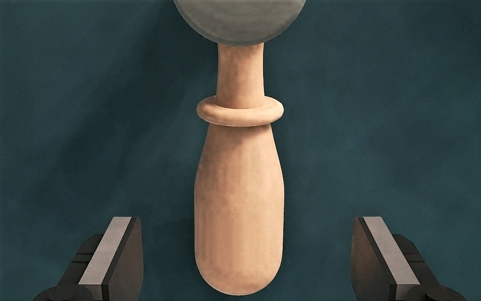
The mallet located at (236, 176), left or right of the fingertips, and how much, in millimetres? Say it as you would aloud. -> Three millimetres left.
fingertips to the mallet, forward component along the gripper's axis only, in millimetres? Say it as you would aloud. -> Thirteen millimetres.
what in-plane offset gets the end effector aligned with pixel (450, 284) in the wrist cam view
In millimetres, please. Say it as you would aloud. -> Seventy-six millimetres right, thirty-six millimetres down.
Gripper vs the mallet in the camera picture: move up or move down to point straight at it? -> Up.
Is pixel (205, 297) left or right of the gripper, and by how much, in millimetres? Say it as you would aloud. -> Fifteen millimetres left.
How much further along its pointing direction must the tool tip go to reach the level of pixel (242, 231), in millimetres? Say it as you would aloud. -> Eleven millimetres.
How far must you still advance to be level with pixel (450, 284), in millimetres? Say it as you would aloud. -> Thirty-eight millimetres.
